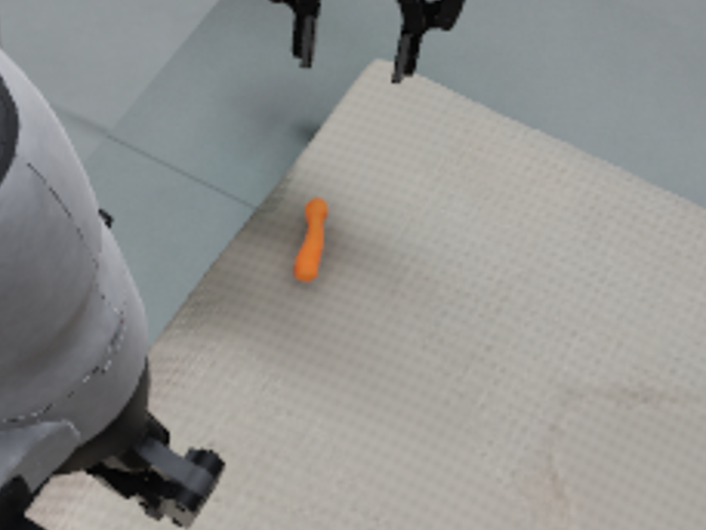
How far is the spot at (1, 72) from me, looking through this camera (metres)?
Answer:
0.378
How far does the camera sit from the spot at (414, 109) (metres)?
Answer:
1.145
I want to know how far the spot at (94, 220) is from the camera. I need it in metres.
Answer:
0.431
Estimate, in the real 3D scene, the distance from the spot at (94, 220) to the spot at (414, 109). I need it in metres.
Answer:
0.732
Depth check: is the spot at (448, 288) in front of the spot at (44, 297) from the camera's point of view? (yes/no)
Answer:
No
